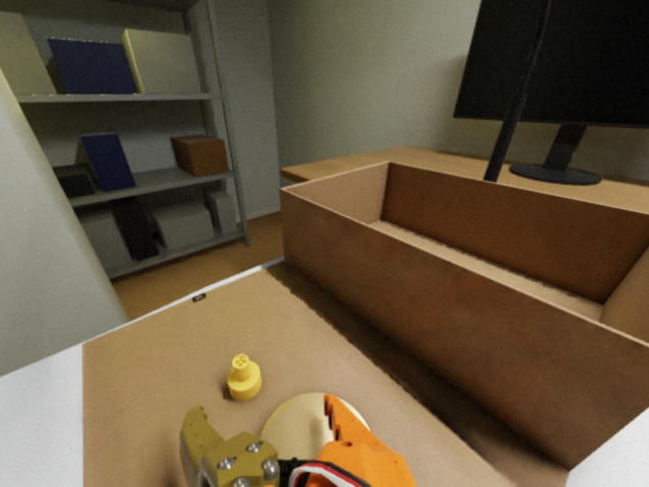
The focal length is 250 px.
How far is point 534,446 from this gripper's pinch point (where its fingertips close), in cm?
15.6

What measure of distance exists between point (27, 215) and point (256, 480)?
2.300 ft

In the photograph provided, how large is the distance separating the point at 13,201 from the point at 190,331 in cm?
52.9

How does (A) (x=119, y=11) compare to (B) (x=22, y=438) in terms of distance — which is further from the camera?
(A) (x=119, y=11)

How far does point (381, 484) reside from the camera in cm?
8.0

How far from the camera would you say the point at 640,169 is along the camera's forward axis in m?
0.752

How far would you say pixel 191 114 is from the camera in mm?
1617

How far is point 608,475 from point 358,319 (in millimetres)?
182

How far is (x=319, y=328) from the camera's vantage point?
253 millimetres

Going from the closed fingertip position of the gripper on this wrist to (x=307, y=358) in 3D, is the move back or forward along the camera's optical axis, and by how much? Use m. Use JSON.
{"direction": "forward", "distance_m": 0.062}

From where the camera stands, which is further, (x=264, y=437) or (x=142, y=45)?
(x=142, y=45)

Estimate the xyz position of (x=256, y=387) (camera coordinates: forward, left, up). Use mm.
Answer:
(190, 53, -109)

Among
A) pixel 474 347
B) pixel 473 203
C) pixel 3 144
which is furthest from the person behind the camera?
pixel 3 144

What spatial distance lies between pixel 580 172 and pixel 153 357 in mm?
1029

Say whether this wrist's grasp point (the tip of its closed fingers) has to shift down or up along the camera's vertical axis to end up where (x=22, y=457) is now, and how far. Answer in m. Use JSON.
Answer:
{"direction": "down", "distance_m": 0.042}

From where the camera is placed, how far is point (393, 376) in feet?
0.696

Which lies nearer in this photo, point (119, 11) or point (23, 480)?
point (23, 480)

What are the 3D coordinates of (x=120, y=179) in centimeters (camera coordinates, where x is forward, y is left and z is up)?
(122.2, 103.7, 32.4)

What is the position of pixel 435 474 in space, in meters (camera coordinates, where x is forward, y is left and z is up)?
(0.159, -0.067, -0.140)

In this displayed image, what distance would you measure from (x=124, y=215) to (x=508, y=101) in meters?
1.686

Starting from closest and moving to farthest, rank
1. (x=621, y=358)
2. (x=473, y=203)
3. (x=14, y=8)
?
(x=621, y=358)
(x=473, y=203)
(x=14, y=8)

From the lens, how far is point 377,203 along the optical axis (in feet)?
1.474

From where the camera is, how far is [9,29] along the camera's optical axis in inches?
33.49

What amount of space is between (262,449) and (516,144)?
116.7 cm

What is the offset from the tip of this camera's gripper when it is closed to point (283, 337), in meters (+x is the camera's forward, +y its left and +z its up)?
(0.081, 0.026, 0.007)

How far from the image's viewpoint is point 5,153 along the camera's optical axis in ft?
1.381

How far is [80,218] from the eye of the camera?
125.0 centimetres
